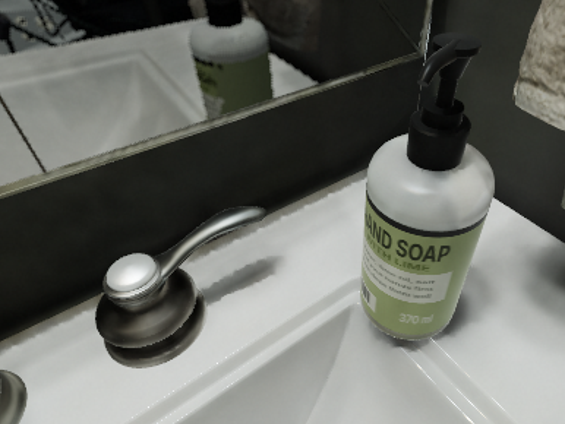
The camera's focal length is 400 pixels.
Comparing the faucet handle at pixel [133, 275] with the soap bottle at pixel [436, 225], the nearer to the camera is the soap bottle.
Of pixel [391, 88] and pixel [382, 328], the one in front from the camera's view is pixel [382, 328].
The camera sees pixel [73, 291] at a depth of 308mm.
